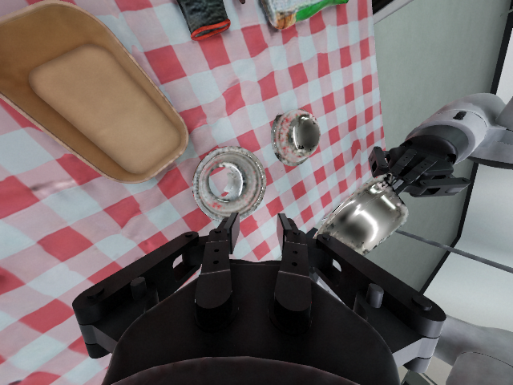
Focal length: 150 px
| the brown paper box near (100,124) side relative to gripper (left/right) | Left. |
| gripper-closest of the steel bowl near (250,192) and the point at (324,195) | The steel bowl near (250,192). |
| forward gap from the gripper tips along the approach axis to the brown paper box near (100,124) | 3 in. |
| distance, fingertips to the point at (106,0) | 13 in. |
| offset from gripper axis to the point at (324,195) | 7 in to the right and 2 in down. |
